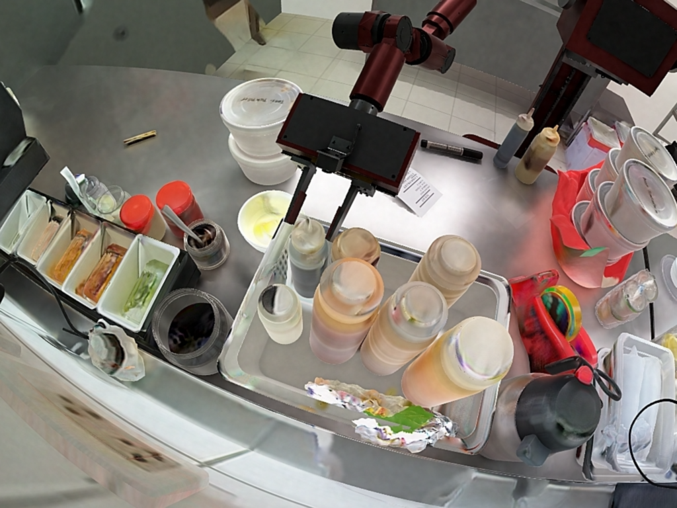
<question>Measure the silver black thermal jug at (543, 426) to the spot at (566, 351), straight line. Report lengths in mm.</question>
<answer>The Euclidean distance from the silver black thermal jug at (543, 426) to the spot at (566, 351) measures 177 mm.</answer>
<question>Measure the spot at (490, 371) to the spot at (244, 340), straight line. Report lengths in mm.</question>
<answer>The Euclidean distance from the spot at (490, 371) to the spot at (244, 340) measures 304 mm.</answer>
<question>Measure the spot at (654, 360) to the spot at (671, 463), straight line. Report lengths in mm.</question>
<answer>The Euclidean distance from the spot at (654, 360) to the spot at (671, 463) measures 182 mm.</answer>
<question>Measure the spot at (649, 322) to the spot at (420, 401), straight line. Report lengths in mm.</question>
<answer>The Euclidean distance from the spot at (649, 322) to the spot at (420, 401) measures 597 mm.</answer>
